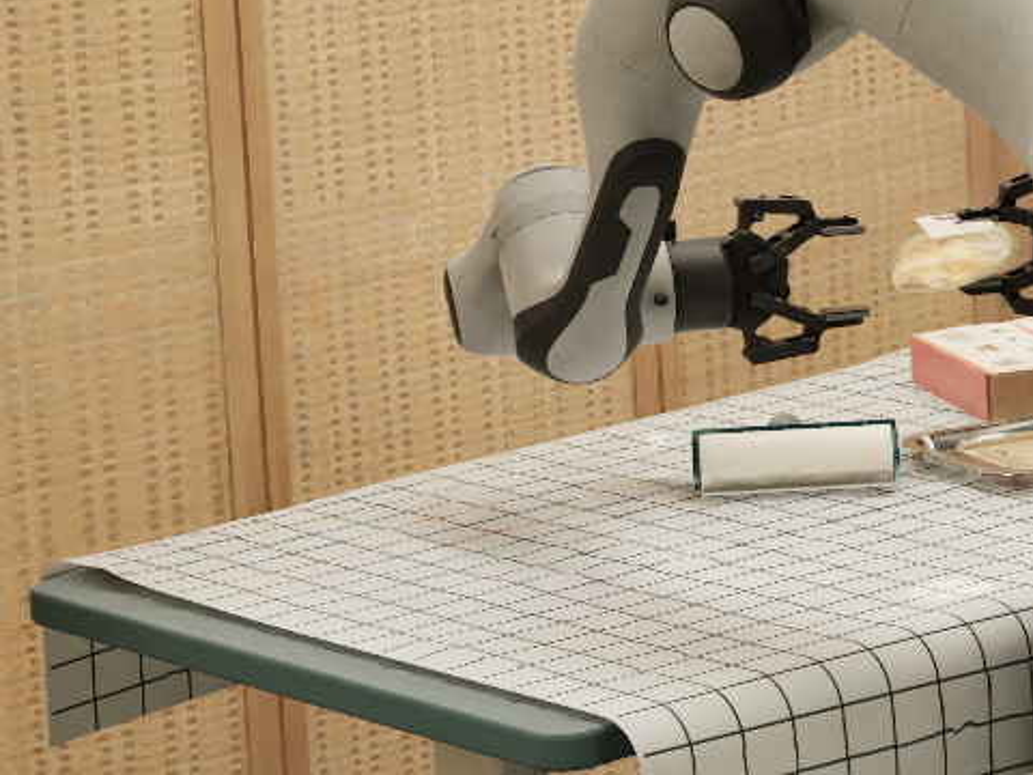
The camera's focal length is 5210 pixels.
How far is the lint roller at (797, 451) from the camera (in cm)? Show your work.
Physical size ~ 16.5 cm
Endpoints: (693, 457), (899, 446)
Apparent size = sqrt((899 - 693)**2 + (457 - 446)**2) = 206 px
Distance = focal length * physical size / apparent size = 5210 * 16.5 / 206 = 417.3 cm
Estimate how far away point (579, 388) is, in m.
4.865
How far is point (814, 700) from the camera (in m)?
3.643
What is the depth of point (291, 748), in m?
4.631
